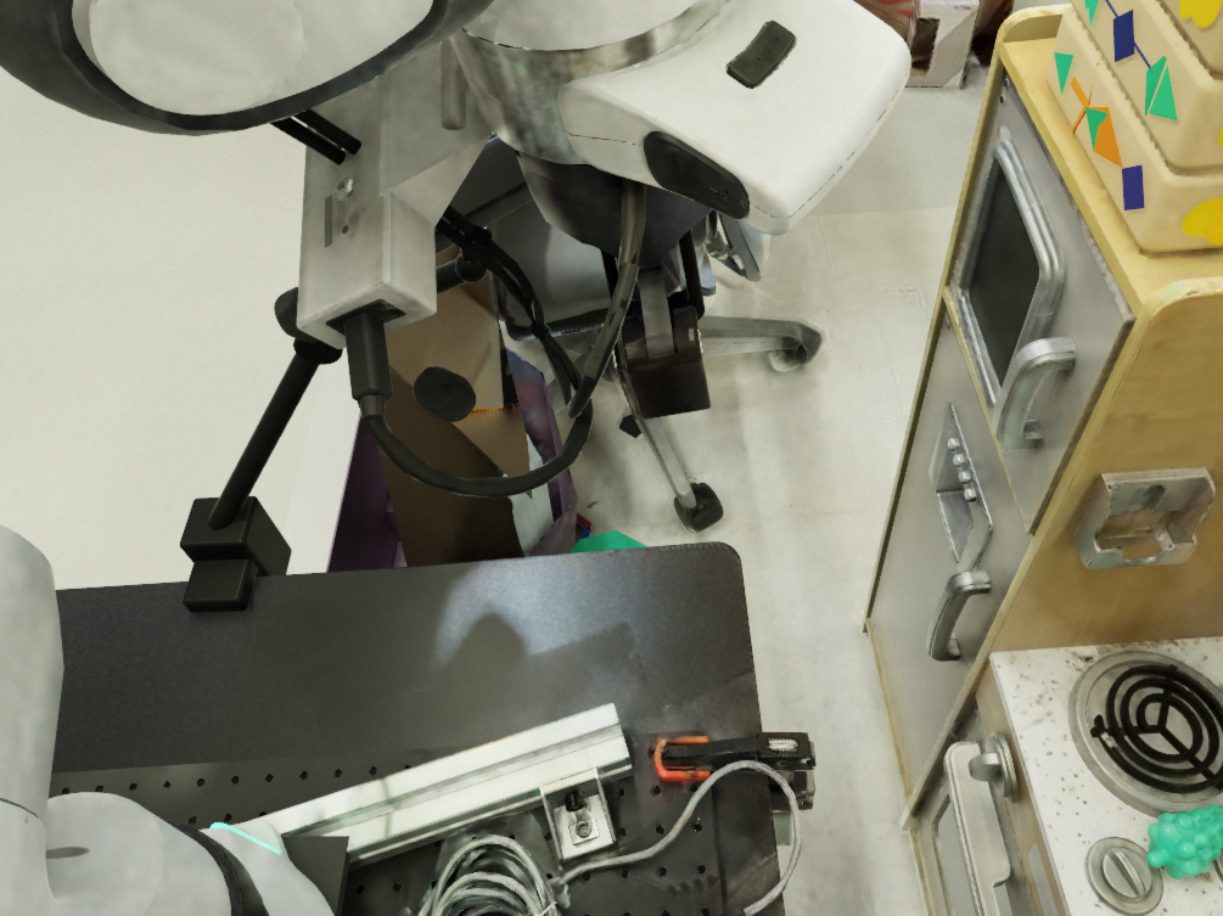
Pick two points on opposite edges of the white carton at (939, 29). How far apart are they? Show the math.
Real size ≈ 14.7 cm
Opposite edges: (909, 26), (972, 34)
Size in pixels = √((972 − 909)² + (34 − 26)²) = 64 px
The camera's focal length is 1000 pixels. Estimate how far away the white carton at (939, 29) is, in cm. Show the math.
Depth = focal length × real size ÷ size in pixels = 1000 × 14.7 ÷ 64 = 229.7 cm
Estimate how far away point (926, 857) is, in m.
1.221
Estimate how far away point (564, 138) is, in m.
0.278
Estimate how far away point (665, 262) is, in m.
0.344
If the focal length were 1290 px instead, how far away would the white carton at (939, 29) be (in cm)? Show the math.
Depth = focal length × real size ÷ size in pixels = 1290 × 14.7 ÷ 64 = 296.3 cm
